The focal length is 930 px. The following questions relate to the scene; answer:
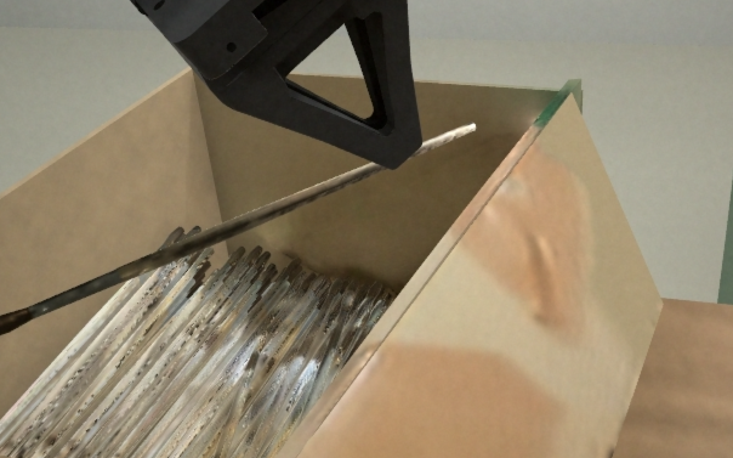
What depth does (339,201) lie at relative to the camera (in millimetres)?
513

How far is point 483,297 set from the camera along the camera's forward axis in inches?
12.46

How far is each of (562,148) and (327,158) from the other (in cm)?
15.1

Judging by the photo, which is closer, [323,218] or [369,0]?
[369,0]

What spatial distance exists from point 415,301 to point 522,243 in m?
0.07

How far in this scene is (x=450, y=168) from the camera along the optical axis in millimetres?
475

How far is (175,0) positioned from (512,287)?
0.16 meters

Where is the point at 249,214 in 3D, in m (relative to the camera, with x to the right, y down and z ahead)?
(-0.038, -0.005, 0.298)

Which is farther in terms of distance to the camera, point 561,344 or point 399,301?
point 561,344

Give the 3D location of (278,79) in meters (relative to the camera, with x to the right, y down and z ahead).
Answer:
(-0.025, -0.043, 0.265)

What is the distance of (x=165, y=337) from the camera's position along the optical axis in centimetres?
44.5

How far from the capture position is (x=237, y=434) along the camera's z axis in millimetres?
408

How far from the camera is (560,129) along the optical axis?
0.40 meters

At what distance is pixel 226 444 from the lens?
1.293 ft

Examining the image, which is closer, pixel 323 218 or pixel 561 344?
pixel 561 344

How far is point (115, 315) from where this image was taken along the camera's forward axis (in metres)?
0.44
